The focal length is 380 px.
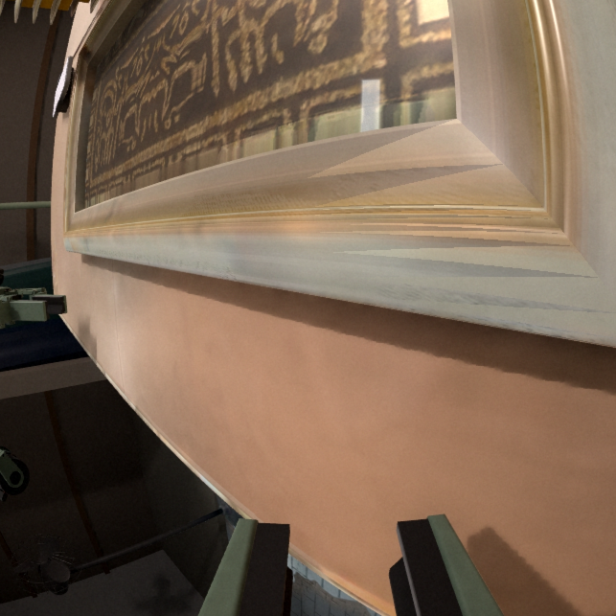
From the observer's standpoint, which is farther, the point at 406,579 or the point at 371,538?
the point at 371,538

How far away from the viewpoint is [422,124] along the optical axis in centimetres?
8.1

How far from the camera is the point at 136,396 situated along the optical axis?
0.317 m

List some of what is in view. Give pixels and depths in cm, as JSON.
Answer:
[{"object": "rectangular panel", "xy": [389, 107], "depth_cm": 8.7}, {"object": "white phone", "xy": [64, 83], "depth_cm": 45.4}]

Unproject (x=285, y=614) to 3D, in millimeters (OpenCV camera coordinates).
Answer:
(-6, 70, 67)

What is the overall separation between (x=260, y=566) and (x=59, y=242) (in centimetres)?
70.3

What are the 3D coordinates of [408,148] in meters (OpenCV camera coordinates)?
(0.024, -0.038, 0.083)

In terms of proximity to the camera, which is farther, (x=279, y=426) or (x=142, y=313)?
(x=142, y=313)

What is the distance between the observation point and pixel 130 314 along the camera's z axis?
0.295 metres

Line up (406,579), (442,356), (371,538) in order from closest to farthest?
(406,579) < (442,356) < (371,538)

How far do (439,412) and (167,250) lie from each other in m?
0.135

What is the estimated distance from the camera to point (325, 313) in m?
0.136

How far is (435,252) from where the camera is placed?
0.074m

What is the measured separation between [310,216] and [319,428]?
0.087 meters

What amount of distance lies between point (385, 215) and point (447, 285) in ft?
0.070

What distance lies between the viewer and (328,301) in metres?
0.134

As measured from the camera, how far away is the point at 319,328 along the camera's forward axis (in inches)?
5.48

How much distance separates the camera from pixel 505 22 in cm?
5.7
